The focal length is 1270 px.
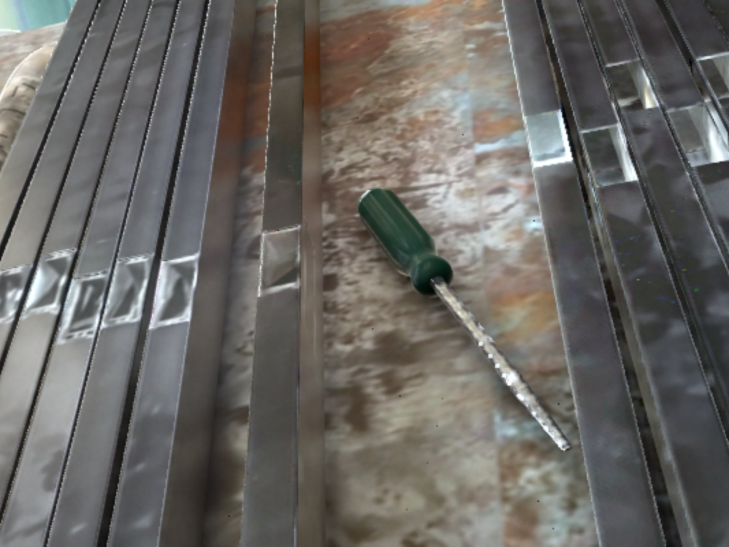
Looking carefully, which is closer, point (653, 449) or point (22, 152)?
point (653, 449)

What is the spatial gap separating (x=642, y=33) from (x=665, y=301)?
0.227 m

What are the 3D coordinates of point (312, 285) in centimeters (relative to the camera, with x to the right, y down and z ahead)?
(-2.2, 0.5, 54.8)

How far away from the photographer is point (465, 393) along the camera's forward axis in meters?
0.497

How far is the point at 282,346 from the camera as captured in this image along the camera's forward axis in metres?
0.480

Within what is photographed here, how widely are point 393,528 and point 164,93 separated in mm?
351

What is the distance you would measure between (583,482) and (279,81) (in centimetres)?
32.3

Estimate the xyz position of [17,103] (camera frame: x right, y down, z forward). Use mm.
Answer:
(-212, -104, 777)

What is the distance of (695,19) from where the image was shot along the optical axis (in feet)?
2.090

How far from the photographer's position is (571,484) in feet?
1.451

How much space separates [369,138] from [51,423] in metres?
0.279

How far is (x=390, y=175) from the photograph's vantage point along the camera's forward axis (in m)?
0.654

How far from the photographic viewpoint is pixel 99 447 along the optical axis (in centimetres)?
45.9

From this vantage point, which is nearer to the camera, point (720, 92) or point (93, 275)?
point (93, 275)

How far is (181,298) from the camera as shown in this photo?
0.531m

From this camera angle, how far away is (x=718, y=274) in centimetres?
46.0

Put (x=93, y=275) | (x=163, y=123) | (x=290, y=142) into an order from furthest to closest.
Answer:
(x=163, y=123), (x=290, y=142), (x=93, y=275)

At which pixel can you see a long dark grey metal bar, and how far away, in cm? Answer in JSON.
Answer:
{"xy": [294, 439], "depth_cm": 43.3}
